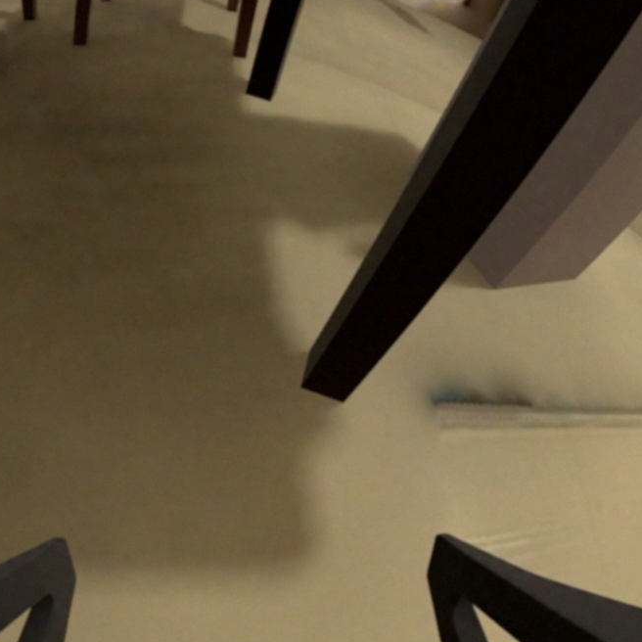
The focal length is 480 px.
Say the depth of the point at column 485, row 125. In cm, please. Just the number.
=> 30.2
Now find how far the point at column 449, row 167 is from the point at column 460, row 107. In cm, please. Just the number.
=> 5.0
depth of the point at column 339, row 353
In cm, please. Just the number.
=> 52.8
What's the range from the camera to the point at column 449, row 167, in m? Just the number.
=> 0.334
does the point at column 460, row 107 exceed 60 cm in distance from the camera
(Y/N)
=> N
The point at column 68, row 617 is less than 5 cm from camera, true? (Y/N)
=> N
